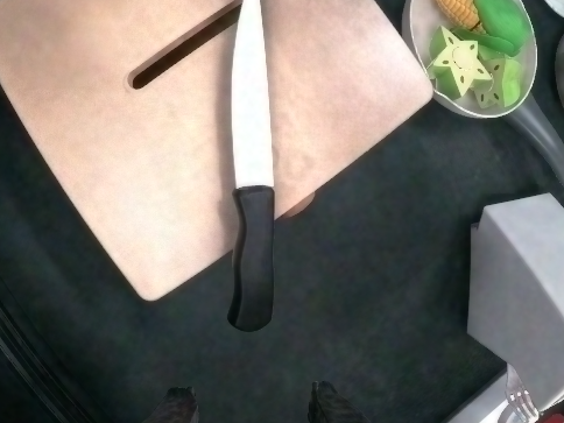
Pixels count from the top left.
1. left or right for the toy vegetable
right
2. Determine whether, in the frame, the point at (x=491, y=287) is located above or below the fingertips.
above
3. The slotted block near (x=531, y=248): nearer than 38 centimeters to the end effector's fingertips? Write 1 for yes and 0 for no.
1
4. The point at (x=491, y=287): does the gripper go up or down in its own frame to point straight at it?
down
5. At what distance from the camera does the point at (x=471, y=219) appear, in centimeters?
~26.0 centimeters
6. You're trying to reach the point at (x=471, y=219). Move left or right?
right
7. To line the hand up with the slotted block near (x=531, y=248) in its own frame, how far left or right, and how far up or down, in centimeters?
right 18.8 centimeters, then down 3.7 centimeters
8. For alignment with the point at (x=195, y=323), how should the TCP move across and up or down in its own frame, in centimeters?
left 2.9 centimeters, then down 11.3 centimeters
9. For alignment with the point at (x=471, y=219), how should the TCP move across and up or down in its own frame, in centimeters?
right 17.9 centimeters, then down 5.0 centimeters
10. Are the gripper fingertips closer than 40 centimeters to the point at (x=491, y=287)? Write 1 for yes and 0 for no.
1
